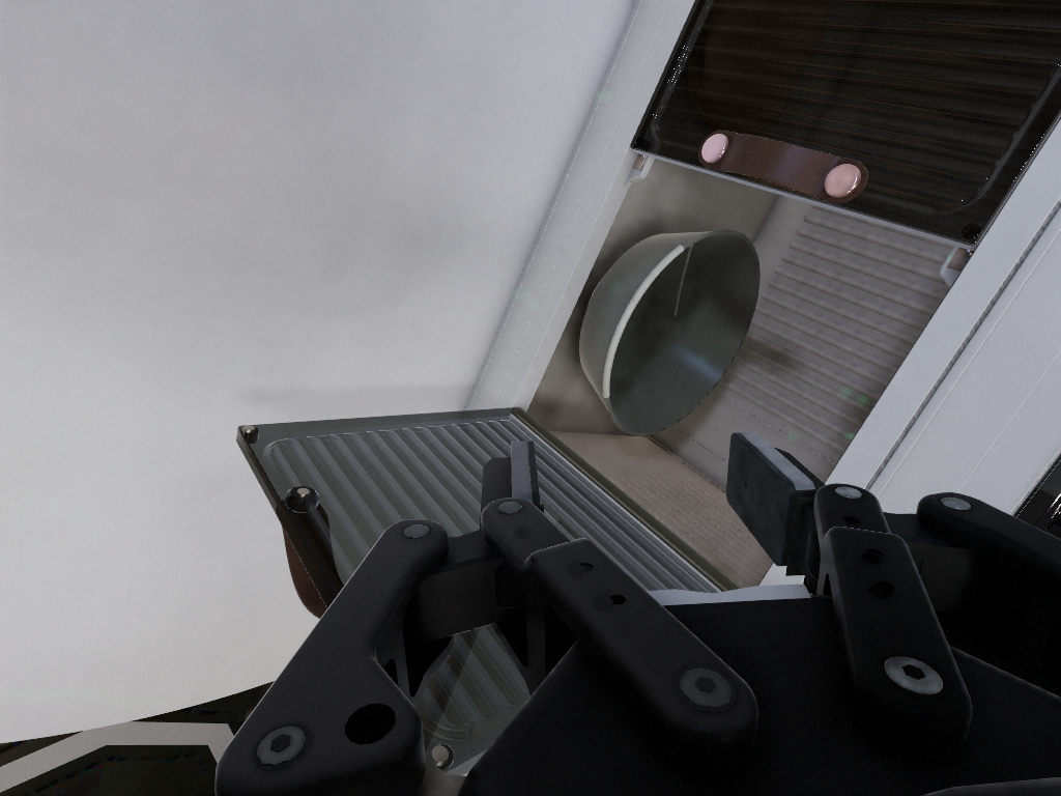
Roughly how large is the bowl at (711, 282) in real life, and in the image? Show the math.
Physical size ≈ 16.3 cm
Opposite edges: (604, 405), (734, 231)
Apparent size = √((734 - 604)² + (405 - 231)²) = 217 px
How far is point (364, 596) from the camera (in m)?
0.093
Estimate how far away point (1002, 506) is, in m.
0.232
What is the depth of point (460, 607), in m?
0.113
